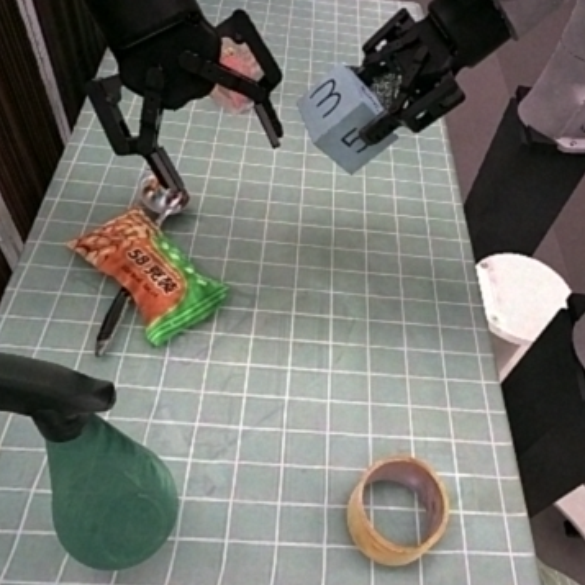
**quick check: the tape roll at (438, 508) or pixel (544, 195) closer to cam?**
the tape roll at (438, 508)

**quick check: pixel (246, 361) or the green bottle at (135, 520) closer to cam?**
the green bottle at (135, 520)

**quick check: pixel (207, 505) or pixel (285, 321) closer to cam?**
pixel (207, 505)

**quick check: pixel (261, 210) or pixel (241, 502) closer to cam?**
pixel (241, 502)

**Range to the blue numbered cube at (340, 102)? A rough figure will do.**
22 inches

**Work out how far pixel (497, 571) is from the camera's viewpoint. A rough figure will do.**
21 inches

